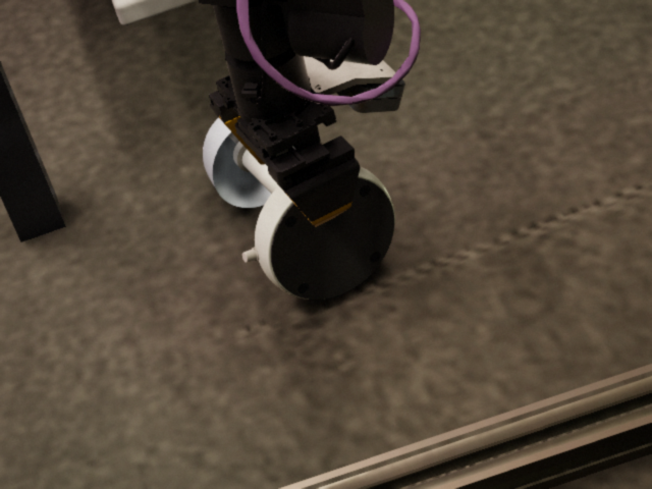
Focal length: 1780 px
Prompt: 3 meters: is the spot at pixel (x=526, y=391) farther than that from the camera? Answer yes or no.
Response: no

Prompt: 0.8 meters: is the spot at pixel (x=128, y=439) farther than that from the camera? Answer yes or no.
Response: yes

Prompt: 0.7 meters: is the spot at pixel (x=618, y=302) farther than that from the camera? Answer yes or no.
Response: yes

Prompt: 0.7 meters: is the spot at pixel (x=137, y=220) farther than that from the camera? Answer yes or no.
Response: yes

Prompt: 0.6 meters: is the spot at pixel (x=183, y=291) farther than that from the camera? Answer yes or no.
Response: yes

